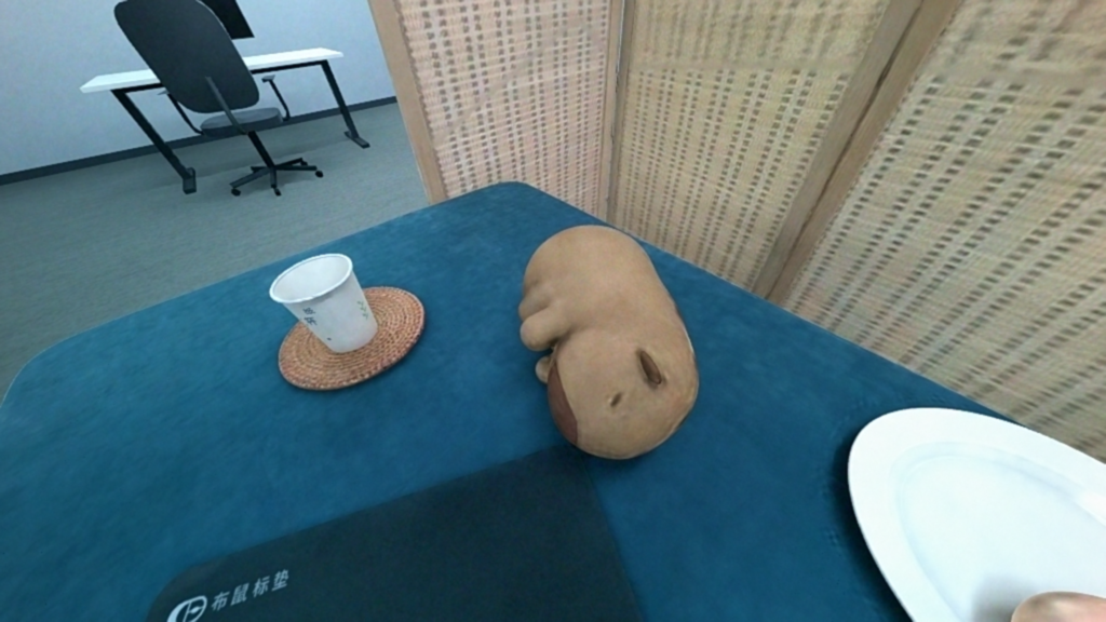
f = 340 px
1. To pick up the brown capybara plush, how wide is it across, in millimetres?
135 millimetres
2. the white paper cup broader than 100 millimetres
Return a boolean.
false
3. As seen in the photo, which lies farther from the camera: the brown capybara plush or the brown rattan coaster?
the brown rattan coaster
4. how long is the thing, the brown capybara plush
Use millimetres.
191 millimetres
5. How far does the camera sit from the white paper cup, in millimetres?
359 millimetres
